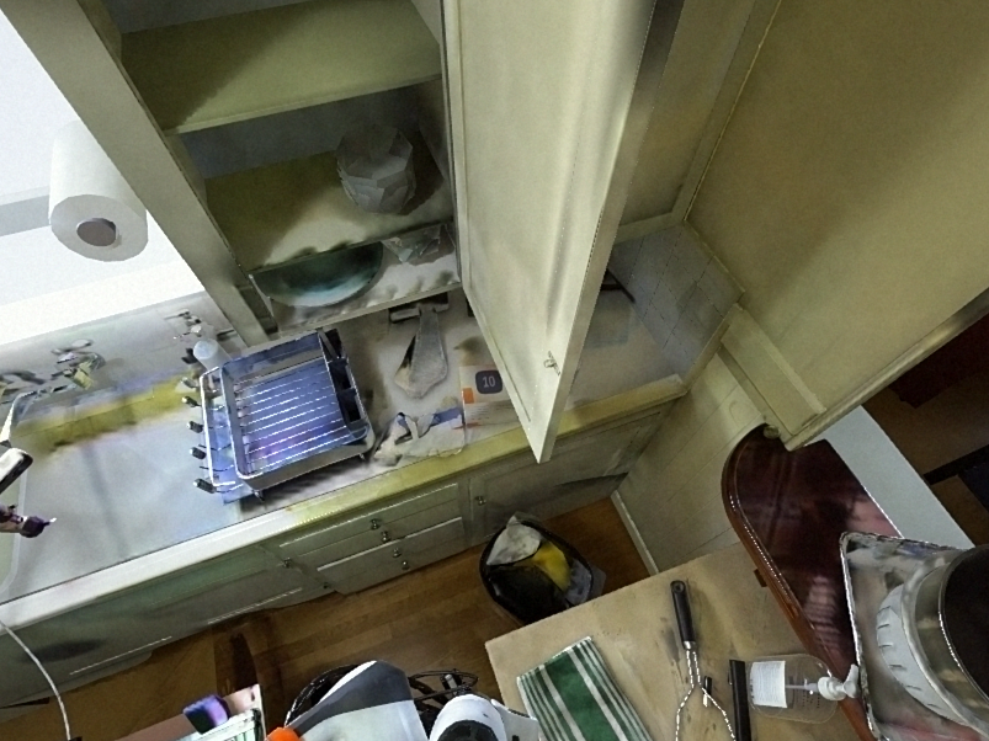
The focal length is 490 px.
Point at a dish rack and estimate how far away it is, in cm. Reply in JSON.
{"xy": [361, 444], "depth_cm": 112.1}
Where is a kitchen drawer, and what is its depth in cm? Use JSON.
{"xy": [411, 507], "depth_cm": 130.7}
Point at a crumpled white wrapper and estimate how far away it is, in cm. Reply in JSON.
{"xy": [448, 433], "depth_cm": 120.5}
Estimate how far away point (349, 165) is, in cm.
88.7
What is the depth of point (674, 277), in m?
1.19
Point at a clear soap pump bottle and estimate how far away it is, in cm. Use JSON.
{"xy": [772, 682], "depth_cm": 85.2}
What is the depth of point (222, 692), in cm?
172.4
